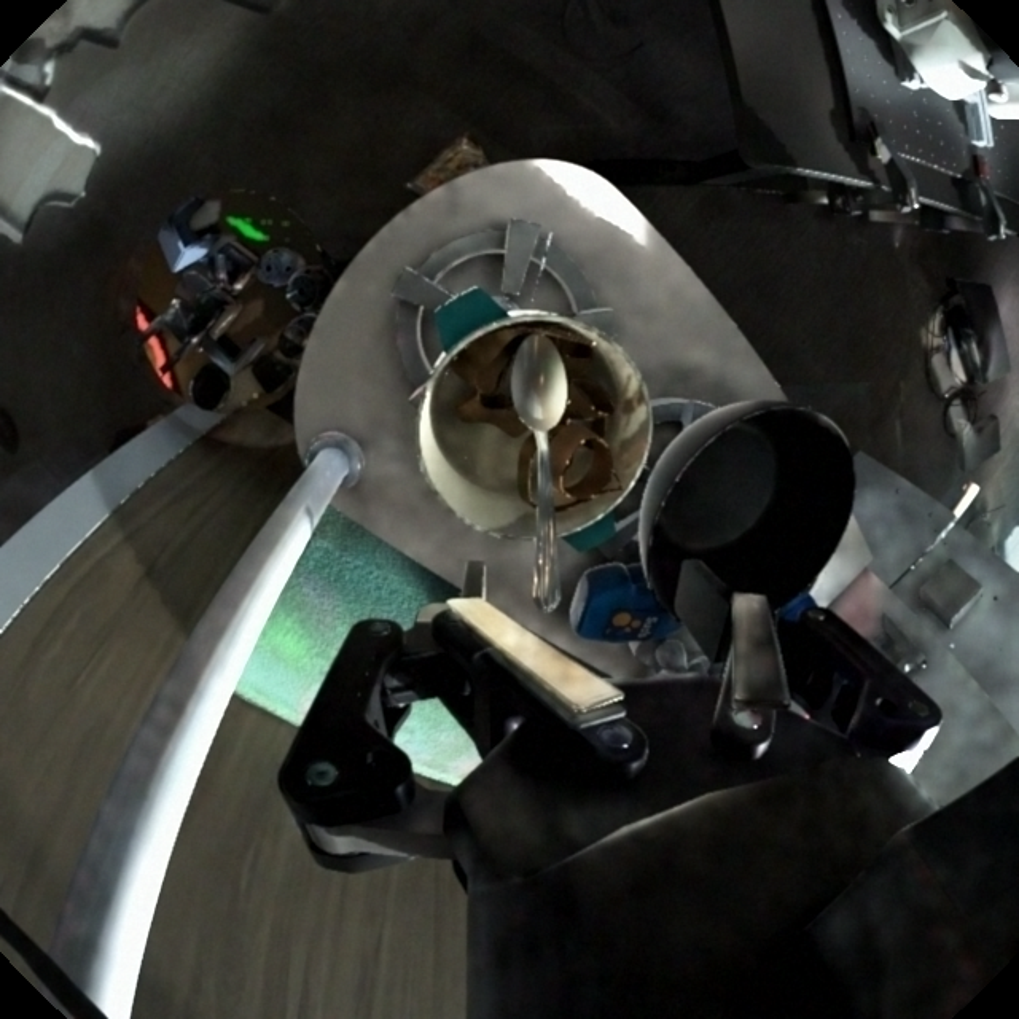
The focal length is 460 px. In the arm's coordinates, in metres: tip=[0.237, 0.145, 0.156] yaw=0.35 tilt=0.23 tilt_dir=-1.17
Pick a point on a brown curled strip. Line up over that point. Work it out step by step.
Brown curled strip: at (502, 339)
Where the gripper would land: (550, 458)
Gap right in the image: about -0.029 m
Gap up in the image: about 0.065 m
Image right, in the arm's axes = (cos(yaw), sin(yaw)) = (cos(0.35), sin(0.35)) = (0.939, 0.343)
Image up, in the arm's axes = (-sin(yaw), cos(yaw)) = (-0.343, 0.939)
Move = gap right * image right + gap up * image up = -0.029 * (0.939, 0.343) + 0.065 * (-0.343, 0.939) = (-0.050, 0.051) m
Target = tip + move = (0.237, 0.145) + (-0.050, 0.051) = (0.187, 0.196) m
Distance to move = sqrt((-0.050)^2 + 0.051^2) = 0.071 m
Lined up to begin with (within 0.02 m)? 0.071 >= 0.02, so no
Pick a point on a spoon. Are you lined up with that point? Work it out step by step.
Spoon: at (537, 400)
Where the gripper would land: (550, 458)
Gap right in the image: about -0.008 m
Gap up in the image: about 0.033 m
Image right, in the arm's axes = (cos(yaw), sin(yaw)) = (cos(0.35), sin(0.35)) = (0.939, 0.343)
Image up, in the arm's axes = (-sin(yaw), cos(yaw)) = (-0.343, 0.939)
Move = gap right * image right + gap up * image up = -0.008 * (0.939, 0.343) + 0.033 * (-0.343, 0.939) = (-0.019, 0.028) m
Target = tip + move = (0.237, 0.145) + (-0.019, 0.028) = (0.218, 0.173) m
Distance to move = sqrt((-0.019)^2 + 0.028^2) = 0.034 m
Lined up (within 0.02 m)? 0.034 >= 0.02, so no
